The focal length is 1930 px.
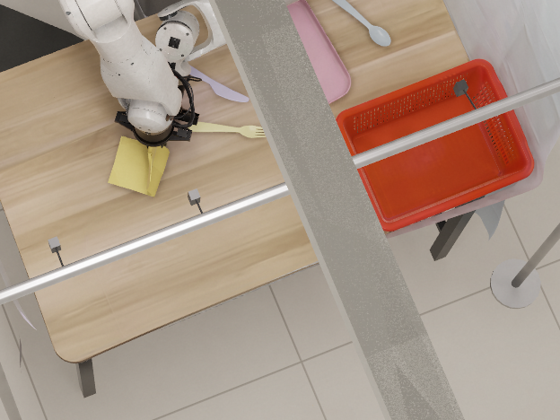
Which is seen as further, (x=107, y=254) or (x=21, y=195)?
(x=21, y=195)

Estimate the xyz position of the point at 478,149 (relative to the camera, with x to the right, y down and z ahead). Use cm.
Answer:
(39.9, -12.2, 388.7)

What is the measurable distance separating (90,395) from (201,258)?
78.4 centimetres

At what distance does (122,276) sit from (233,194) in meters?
0.277

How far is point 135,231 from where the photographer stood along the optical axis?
3795 mm

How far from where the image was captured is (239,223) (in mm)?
3814

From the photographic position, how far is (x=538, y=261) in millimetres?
4323

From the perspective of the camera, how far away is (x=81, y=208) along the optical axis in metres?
3.800

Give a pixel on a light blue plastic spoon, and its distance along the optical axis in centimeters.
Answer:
(379, 36), 393.6 centimeters

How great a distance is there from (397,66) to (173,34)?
51.1cm

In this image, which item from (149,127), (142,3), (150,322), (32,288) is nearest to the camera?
(32,288)

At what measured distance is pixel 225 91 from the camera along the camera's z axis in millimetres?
3882

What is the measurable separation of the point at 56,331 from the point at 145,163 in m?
0.380

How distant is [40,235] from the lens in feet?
12.400

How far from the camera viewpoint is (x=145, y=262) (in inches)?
148.83

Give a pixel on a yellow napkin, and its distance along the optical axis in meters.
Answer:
[135, 170], 3.819 meters

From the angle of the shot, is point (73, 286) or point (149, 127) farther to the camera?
point (73, 286)

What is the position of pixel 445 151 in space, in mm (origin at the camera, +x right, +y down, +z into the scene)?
(332, -118, 3881)

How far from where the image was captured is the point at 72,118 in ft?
12.623
